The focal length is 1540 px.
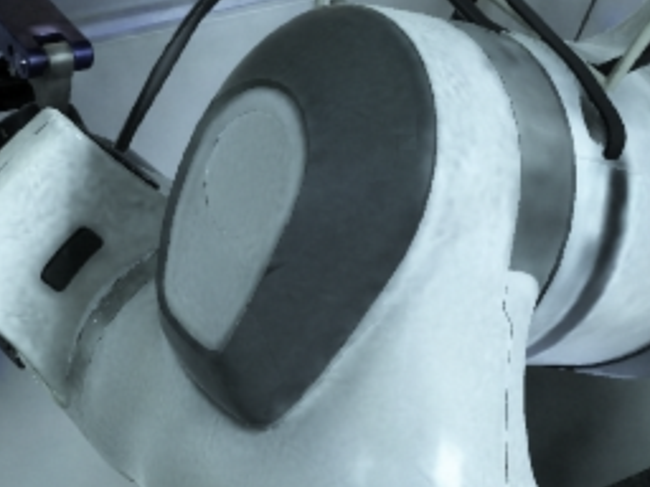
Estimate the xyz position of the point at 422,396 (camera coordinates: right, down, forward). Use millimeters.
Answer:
(24, 38, 385)

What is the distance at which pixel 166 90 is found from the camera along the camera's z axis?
77.1 centimetres

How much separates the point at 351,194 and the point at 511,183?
0.042 m

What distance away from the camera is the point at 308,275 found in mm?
381

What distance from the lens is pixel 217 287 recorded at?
15.72 inches

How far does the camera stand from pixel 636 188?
41.9 centimetres

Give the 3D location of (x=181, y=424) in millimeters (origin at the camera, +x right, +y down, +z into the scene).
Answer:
(-40, 51, 427)

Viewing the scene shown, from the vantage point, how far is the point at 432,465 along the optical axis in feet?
1.264

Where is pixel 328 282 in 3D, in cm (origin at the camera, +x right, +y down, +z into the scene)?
(0.1, 1.0, 38.1)

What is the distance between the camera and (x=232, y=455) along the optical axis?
1.351 ft

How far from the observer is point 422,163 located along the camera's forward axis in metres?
0.375

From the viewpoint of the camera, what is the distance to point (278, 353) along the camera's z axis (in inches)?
15.36

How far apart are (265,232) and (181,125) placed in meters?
0.419

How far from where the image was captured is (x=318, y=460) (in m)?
0.393
